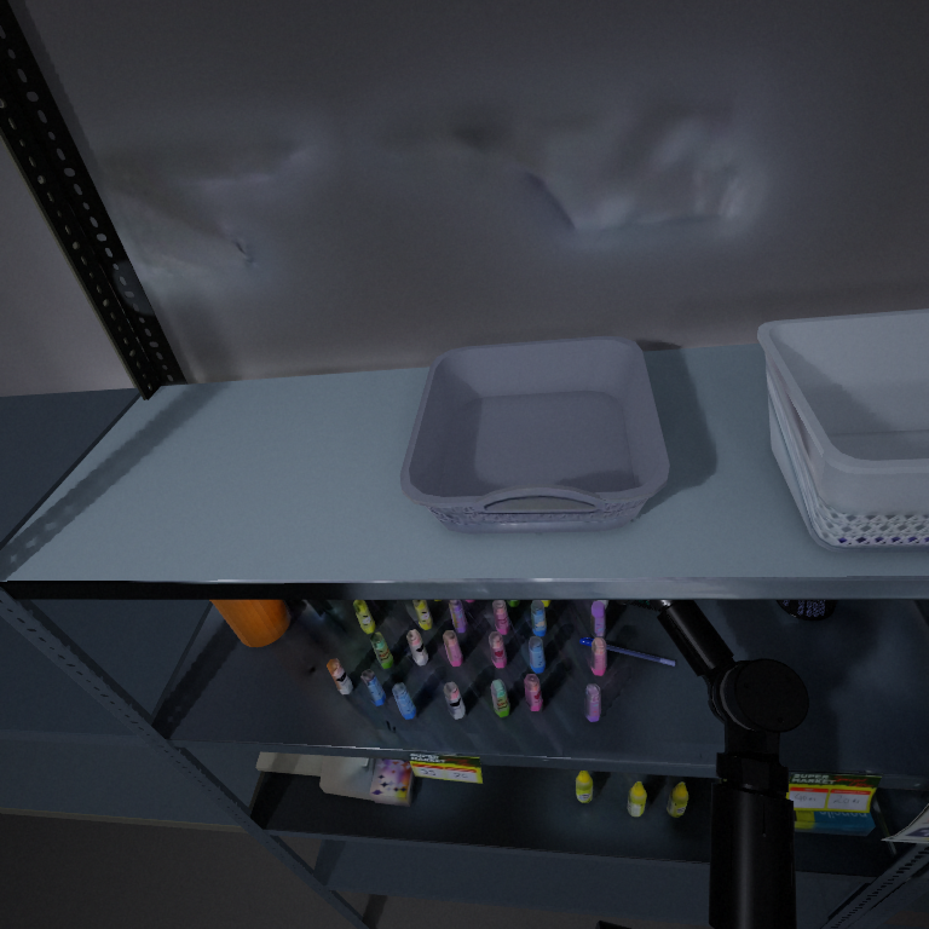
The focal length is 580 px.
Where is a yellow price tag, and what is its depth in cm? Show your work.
Location: (431, 768)
Edge pixels: (411, 765), (481, 770)
Apparent size = √((481 − 411)² + (770 − 765)²) = 70 px
True size ≈ 10.1 cm
Distance from the camera = focal length × true size / apparent size = 580 × 10.1 / 70 = 83.7 cm
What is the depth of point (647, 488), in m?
0.495
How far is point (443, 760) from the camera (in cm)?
80.3
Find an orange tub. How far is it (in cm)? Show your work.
Location: (253, 629)
Edge pixels: (227, 623), (289, 623)
Apparent size = 289 − 227 = 62 px
True size ≈ 9.9 cm
Distance from the camera = focal length × true size / apparent size = 580 × 9.9 / 62 = 92.6 cm
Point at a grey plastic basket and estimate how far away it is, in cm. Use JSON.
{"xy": [526, 409], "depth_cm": 71.1}
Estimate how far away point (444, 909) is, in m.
1.710
